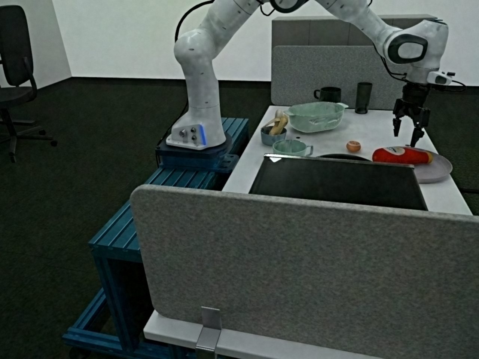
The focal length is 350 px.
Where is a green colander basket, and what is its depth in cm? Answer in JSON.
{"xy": [307, 123], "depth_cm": 154.2}
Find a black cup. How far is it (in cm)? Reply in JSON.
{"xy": [364, 100], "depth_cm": 177.1}
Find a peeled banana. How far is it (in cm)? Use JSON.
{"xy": [283, 121], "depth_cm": 147.3}
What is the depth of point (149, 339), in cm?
135.3
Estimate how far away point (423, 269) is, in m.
0.53
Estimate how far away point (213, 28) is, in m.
1.13
